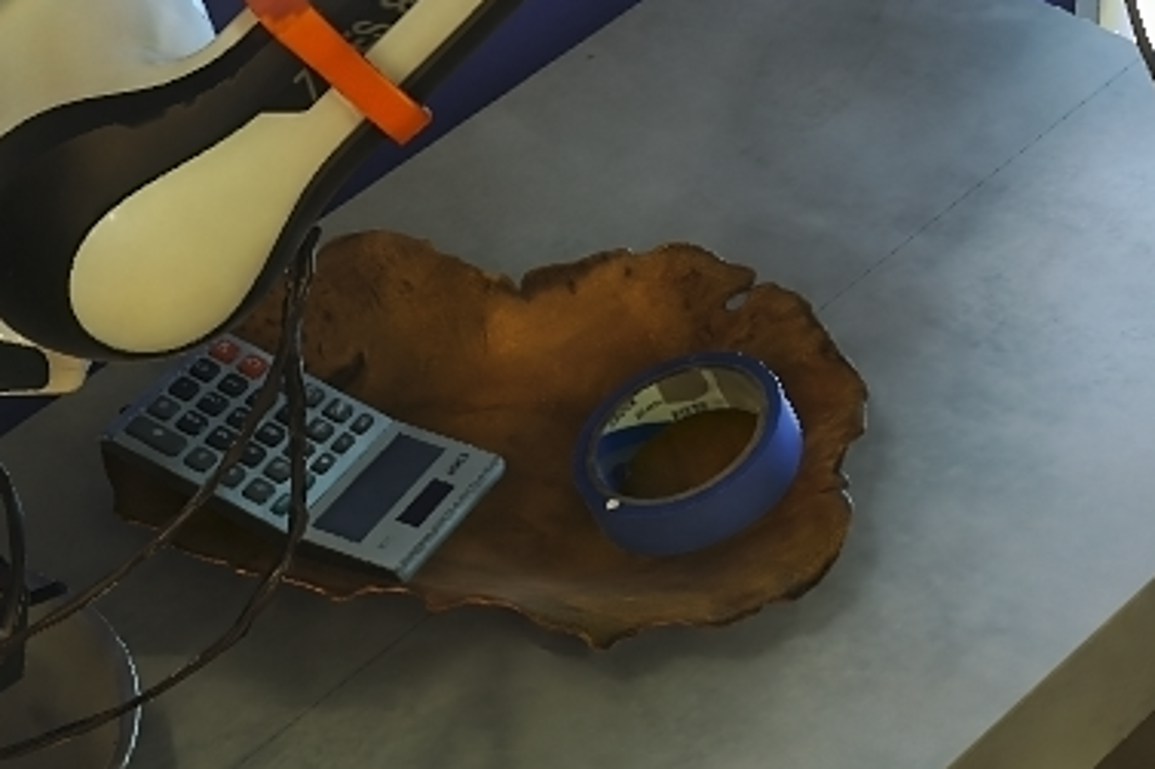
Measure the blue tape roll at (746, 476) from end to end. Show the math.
Actual span ~ 9.3 cm
Opposite edges: (585, 504), (786, 403)
Span in pixels = sqrt((786 - 585)**2 + (504 - 403)**2) = 225 px
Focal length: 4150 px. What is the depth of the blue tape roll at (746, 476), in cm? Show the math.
Distance from the camera = focal length * actual span / span in pixels = 4150 * 9.3 / 225 = 171.5 cm
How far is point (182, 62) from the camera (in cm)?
130.1
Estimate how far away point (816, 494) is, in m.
1.707
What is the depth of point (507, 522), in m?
1.747
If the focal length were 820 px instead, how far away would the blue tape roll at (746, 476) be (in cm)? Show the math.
Distance from the camera = focal length * actual span / span in pixels = 820 * 9.3 / 225 = 33.9 cm
